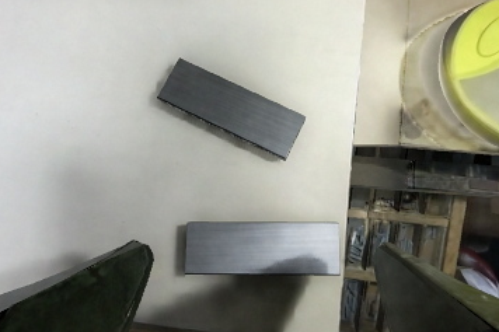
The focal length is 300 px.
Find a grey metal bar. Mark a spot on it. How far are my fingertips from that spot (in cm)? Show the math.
Where the fingertips would meet: pixel (258, 241), depth ≈ 10.7 cm
Grey metal bar: pixel (272, 247), depth ≈ 13.4 cm
Forward = object depth - fingertip depth = 13.4 - 10.7 = 2.7 cm
Right of the fingertips ≈ 0.4 cm
Down from the fingertips ≈ 1.0 cm
Straight-line distance = √(forward² + right² + down²) = √(2.7² + 0.4² + 1.0²) = 2.9 cm
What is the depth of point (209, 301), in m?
0.137
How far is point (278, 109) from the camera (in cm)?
14.3
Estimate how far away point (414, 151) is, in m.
0.475
